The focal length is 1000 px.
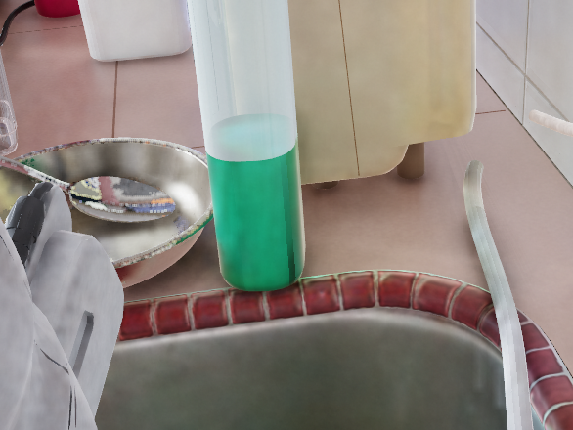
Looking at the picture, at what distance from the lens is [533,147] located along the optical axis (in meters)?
0.666

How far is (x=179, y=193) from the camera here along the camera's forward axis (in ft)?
2.048

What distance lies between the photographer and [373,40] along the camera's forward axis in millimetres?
541

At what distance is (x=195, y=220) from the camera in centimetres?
59.9

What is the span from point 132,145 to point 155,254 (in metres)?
0.141

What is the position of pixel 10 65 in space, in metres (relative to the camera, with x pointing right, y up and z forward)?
(-0.240, 0.129, 0.872)

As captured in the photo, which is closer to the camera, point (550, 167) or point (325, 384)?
point (325, 384)

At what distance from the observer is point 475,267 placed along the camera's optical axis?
545mm

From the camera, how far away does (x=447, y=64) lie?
0.553 metres

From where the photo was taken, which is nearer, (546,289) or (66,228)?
(66,228)

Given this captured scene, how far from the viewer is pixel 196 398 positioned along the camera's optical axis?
1.799 feet

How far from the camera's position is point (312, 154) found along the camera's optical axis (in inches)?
22.43

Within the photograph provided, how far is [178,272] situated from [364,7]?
0.177 m

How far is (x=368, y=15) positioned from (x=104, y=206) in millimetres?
206

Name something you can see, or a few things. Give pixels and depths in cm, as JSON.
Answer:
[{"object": "green liquid bottle", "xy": [243, 47], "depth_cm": 46.6}]

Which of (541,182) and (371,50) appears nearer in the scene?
(371,50)

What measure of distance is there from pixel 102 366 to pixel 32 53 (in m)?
0.582

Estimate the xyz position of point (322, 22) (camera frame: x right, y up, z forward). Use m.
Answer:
(0.019, 0.102, 0.533)
